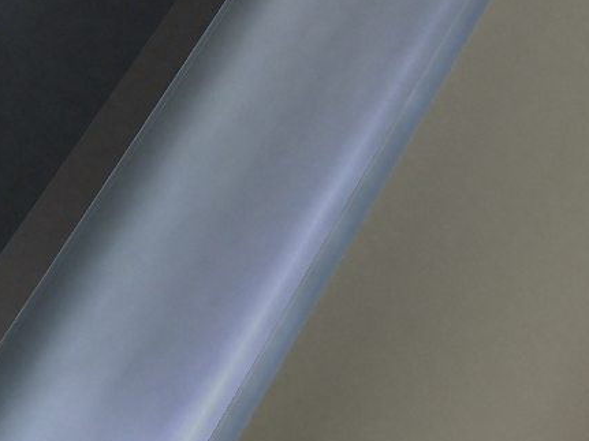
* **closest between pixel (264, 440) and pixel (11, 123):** pixel (264, 440)
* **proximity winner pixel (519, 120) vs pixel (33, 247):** pixel (519, 120)
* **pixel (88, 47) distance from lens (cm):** 113.8
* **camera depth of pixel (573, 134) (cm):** 66.6
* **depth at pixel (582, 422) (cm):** 77.2
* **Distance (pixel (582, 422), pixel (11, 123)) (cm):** 35.5
